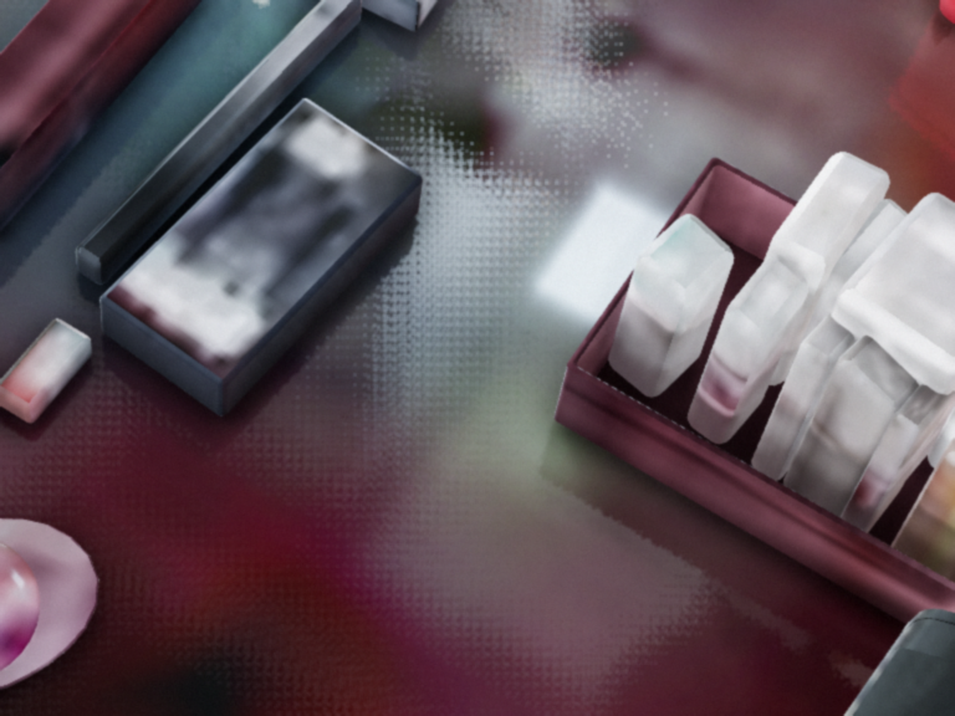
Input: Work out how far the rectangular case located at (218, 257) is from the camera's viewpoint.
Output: 75.9 centimeters
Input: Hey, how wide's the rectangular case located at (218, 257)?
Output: 5.3 centimeters
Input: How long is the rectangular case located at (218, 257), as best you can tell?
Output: 10.6 centimeters
